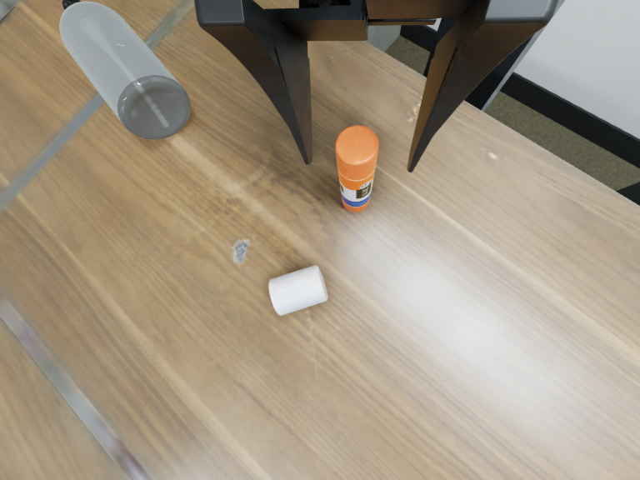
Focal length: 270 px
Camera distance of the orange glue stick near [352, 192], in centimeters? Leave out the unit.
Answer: 21.4
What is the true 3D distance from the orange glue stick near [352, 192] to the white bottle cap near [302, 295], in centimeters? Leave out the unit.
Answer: 9.4
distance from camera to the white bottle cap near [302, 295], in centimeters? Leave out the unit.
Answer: 22.8
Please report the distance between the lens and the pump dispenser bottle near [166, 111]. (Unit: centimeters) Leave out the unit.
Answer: 28.3
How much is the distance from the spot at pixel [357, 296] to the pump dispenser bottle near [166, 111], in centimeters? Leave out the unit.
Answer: 27.1
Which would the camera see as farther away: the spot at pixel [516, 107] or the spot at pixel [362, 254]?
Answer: spot at pixel [516, 107]
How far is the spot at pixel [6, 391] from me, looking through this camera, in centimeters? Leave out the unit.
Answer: 28.0
